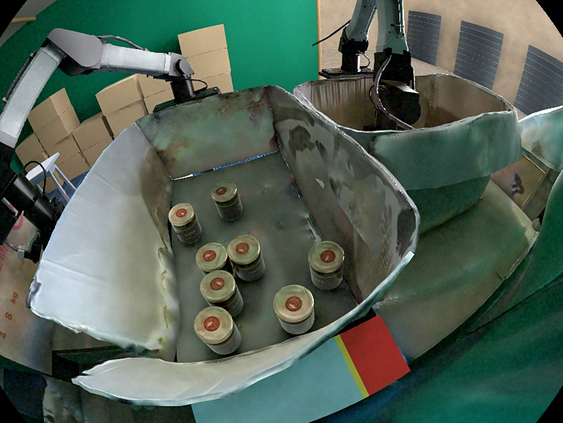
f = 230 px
Depth of the surface at (445, 237) from the viewer? Reply in plain English. Maybe 16.5 inches.
The surface at (363, 86) is it farther from camera than the surface at (311, 321)? yes
Along the viewing direction, how far away is the jar @ (289, 299)? Reply in plain English. 10.2 inches from the camera.
How far from the surface at (254, 170) is the jar @ (289, 299)? Reply in plain English. Roughly 13.4 inches.
At what distance from the camera does the surface at (163, 355) appear? Reply in plain English. Estimated at 9.3 inches.
Which is at a greater distance from the camera, the surface at (79, 198) or the surface at (172, 189)? Reply in plain English. the surface at (172, 189)
